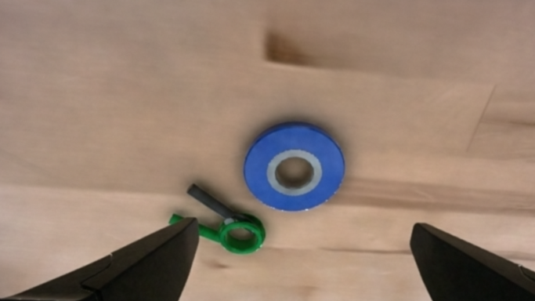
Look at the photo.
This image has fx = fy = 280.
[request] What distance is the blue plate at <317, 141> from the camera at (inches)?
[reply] 6.5 in
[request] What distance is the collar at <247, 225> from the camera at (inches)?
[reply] 7.7 in
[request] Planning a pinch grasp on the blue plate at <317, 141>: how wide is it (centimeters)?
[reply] 6.3 cm
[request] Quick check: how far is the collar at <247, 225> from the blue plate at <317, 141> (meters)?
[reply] 0.077 m
